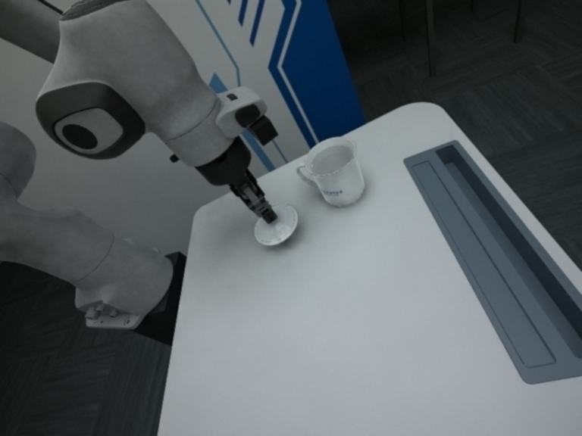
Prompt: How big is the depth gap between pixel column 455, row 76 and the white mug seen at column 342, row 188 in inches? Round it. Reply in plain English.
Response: The range offset of pixel column 455, row 76 beyond the white mug seen at column 342, row 188 is 50 inches.

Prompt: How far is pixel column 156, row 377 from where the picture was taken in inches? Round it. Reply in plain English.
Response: The z-distance from the camera to pixel column 156, row 377 is 55 inches.

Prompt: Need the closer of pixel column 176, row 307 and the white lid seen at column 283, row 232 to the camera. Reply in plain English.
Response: The nearer to the camera, of pixel column 176, row 307 and the white lid seen at column 283, row 232, is the white lid seen at column 283, row 232.

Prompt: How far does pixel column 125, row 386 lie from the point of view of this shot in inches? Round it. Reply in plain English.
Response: From the viewpoint of this photo, pixel column 125, row 386 is 56 inches away.

